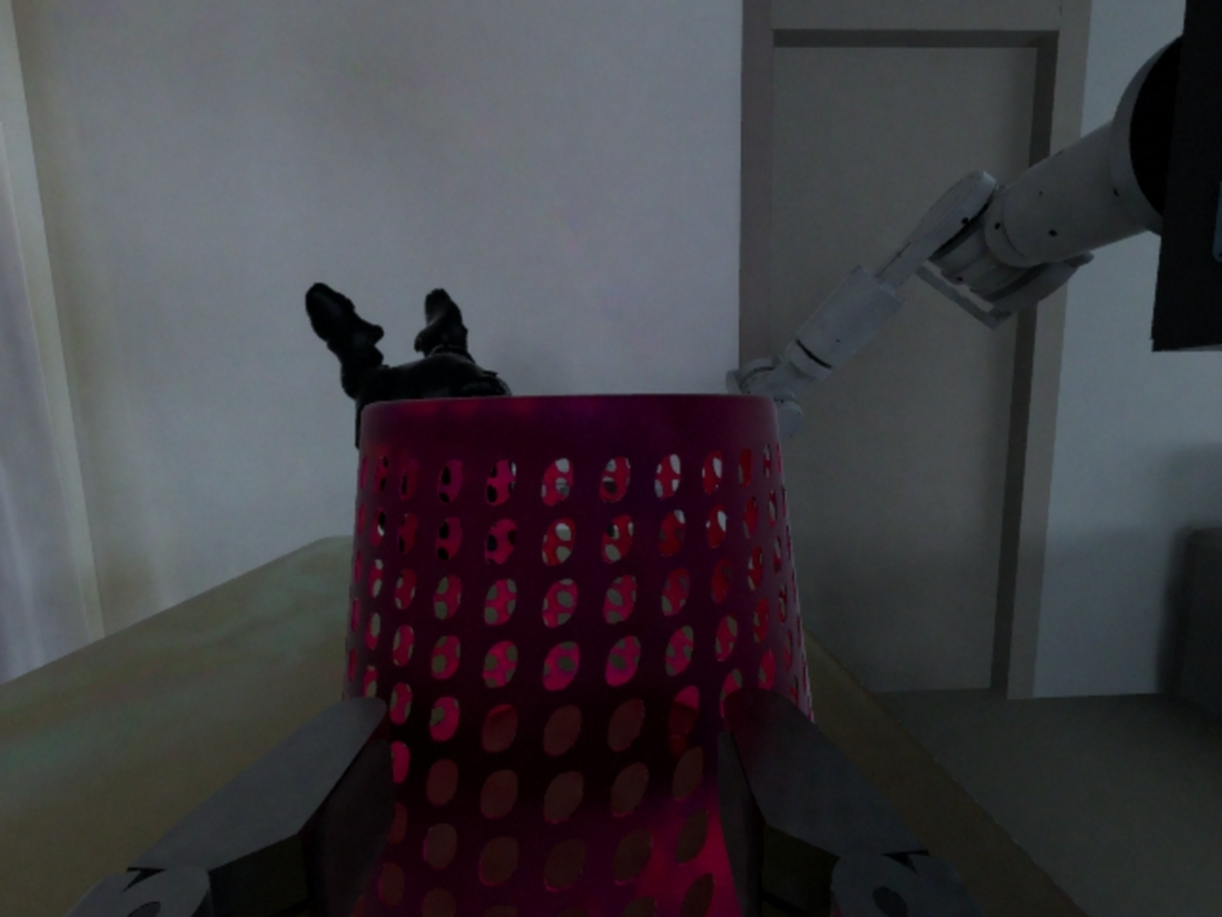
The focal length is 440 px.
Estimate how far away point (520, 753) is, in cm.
13.1
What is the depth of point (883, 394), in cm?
142.5
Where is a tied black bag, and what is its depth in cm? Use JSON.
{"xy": [449, 344], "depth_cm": 65.0}
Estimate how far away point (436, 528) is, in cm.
14.0
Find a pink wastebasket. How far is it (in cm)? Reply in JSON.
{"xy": [665, 541], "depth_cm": 33.5}
